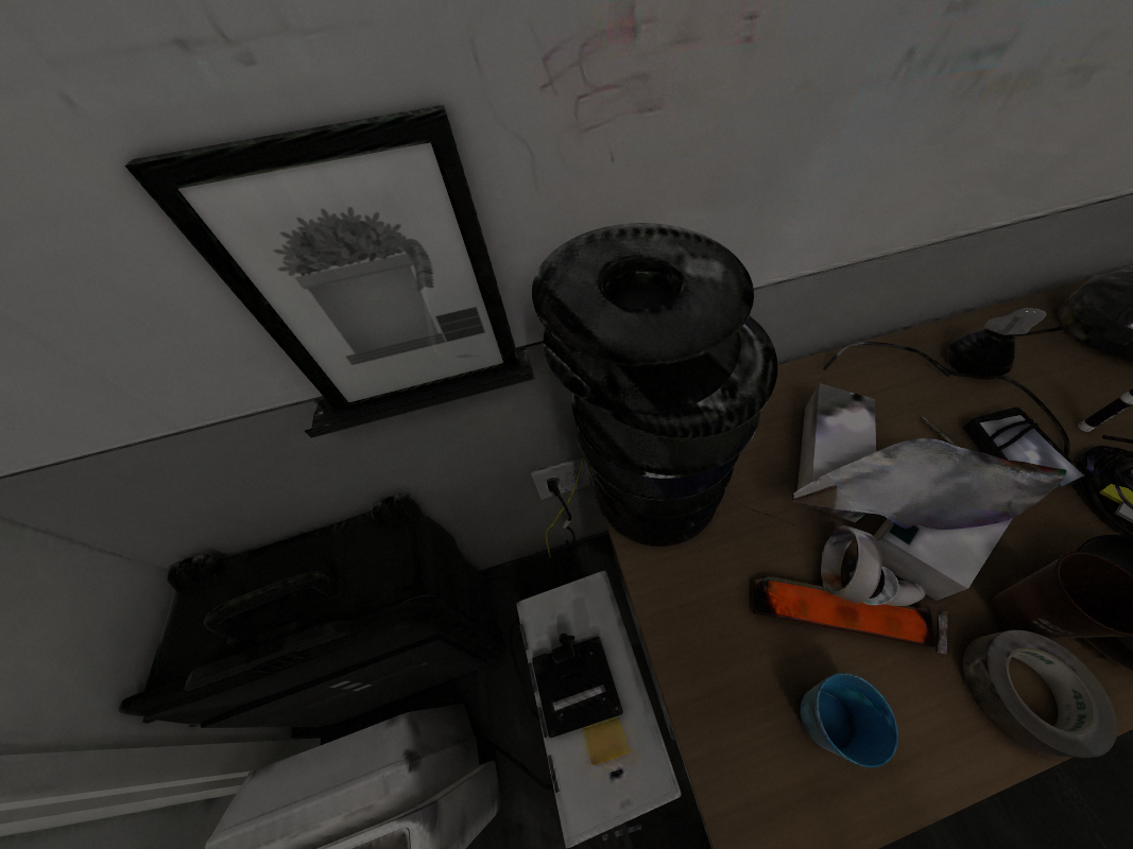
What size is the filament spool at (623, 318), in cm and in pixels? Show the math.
Actual span ≈ 17.4 cm
Edge pixels: (539, 318), (747, 318)
Span in pixels = 747 - 539 = 208 px
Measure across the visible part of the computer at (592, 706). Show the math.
Actual span ≈ 20.6 cm
Edge pixels: (540, 724), (645, 689)
Span in pixels = √((645 - 540)² + (724 - 689)²) = 111 px
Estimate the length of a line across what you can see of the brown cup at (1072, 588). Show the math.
Actual span ≈ 9.5 cm
Edge pixels: (1072, 551), (1074, 637)
Span in pixels = √((1074 - 1072)² + (637 - 551)²) = 86 px
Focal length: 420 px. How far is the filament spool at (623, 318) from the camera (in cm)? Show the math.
Depth = focal length × actual span / span in pixels = 420 × 17.4 / 208 = 35.1 cm
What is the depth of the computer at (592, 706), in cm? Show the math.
Depth = focal length × actual span / span in pixels = 420 × 20.6 / 111 = 77.9 cm
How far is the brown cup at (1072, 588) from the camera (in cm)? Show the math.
Depth = focal length × actual span / span in pixels = 420 × 9.5 / 86 = 46.4 cm
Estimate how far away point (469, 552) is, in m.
1.19
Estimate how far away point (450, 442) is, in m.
0.78
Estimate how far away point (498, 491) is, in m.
0.97
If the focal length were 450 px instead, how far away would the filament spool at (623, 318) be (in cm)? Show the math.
Depth = focal length × actual span / span in pixels = 450 × 17.4 / 208 = 37.6 cm
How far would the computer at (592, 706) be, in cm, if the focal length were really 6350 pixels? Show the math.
Depth = focal length × actual span / span in pixels = 6350 × 20.6 / 111 = 1178.5 cm
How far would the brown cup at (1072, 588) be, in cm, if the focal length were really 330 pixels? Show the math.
Depth = focal length × actual span / span in pixels = 330 × 9.5 / 86 = 36.5 cm
